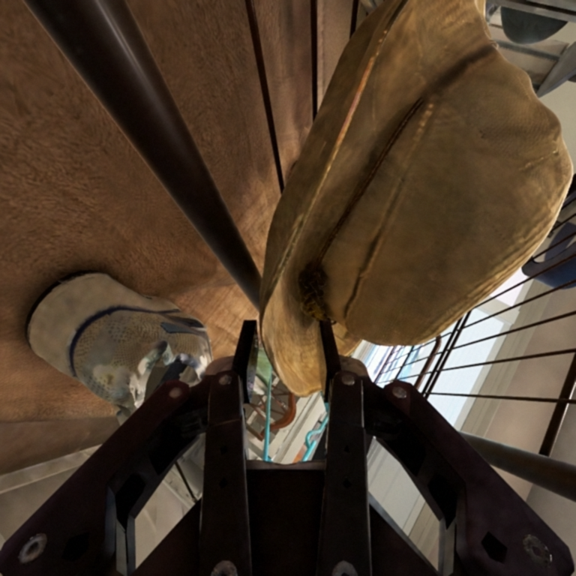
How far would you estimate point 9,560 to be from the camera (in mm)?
63

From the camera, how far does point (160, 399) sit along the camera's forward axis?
0.10 metres

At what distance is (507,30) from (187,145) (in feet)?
1.44

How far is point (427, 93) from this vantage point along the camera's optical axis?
13.0 centimetres

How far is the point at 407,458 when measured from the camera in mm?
103

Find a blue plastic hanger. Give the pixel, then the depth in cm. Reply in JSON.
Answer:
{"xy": [266, 446], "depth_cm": 40.1}

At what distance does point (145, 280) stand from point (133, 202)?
73 millimetres

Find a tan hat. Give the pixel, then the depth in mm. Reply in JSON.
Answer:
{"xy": [449, 194], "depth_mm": 133}

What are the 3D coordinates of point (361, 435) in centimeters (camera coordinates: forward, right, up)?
(8.4, 2.3, -4.6)

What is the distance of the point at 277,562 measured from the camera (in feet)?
0.21

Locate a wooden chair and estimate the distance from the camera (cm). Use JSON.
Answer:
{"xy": [276, 424], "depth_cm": 169.2}

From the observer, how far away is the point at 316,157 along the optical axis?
0.271ft

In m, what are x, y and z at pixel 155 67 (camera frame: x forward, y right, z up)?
(0.053, -0.026, 0.043)

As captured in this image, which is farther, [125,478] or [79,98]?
[79,98]

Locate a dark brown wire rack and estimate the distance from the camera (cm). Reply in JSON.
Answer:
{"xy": [115, 43], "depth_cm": 4.5}

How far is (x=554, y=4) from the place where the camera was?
0.22m

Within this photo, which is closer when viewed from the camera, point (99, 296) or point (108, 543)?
point (108, 543)

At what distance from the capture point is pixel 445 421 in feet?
0.30

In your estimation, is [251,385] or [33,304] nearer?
[251,385]

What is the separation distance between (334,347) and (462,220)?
0.09m

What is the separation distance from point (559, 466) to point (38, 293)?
31.9cm
